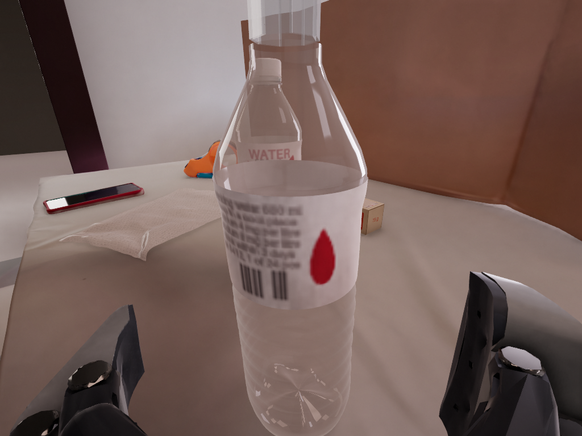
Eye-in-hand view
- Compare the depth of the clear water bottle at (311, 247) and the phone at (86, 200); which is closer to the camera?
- The clear water bottle, I think.
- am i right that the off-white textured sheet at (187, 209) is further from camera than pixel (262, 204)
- yes
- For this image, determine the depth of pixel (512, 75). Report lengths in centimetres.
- Somewhere near 46.1 centimetres.
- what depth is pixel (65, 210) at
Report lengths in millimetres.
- 519 millimetres.
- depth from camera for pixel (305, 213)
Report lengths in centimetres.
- Close to 9.9 centimetres.
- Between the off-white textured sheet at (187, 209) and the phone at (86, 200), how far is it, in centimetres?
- Straight line: 22.0 centimetres.
